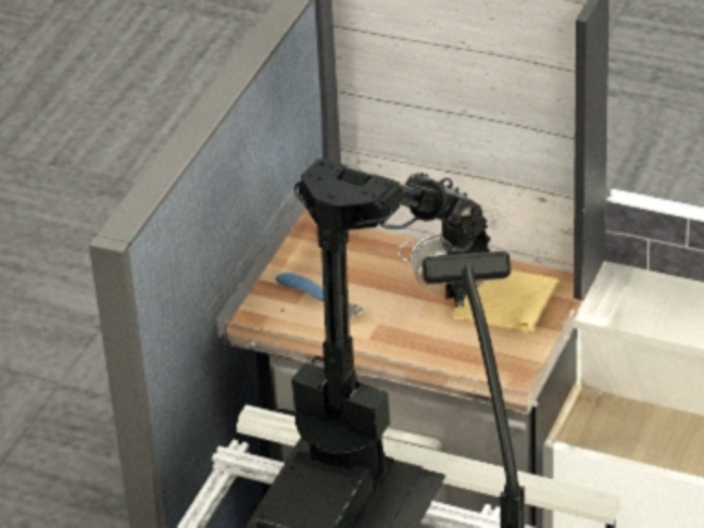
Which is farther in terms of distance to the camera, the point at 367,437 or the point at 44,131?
the point at 44,131

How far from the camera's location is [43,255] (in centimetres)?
420.6

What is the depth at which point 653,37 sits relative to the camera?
4608 mm

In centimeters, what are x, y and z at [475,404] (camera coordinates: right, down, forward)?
(14.8, 16.7, 304.8)

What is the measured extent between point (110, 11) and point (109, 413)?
110.8 centimetres

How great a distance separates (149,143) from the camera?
443.2 centimetres

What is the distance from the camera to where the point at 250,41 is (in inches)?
125.26

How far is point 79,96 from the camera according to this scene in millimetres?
4552

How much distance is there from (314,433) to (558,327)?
410 mm

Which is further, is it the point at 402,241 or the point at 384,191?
the point at 402,241

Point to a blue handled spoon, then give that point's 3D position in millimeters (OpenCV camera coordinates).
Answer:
[301, 283], at (-62, 24, 3152)

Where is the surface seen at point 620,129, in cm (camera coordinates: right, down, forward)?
(46.2, -23.2, 440.0)

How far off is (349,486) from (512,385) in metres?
0.300

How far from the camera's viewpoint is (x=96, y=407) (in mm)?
3912

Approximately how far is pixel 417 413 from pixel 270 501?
0.351 m

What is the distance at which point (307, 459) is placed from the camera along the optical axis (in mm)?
2850

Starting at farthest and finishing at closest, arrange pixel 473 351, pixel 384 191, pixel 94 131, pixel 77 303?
pixel 94 131 → pixel 77 303 → pixel 473 351 → pixel 384 191

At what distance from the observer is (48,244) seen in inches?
166.45
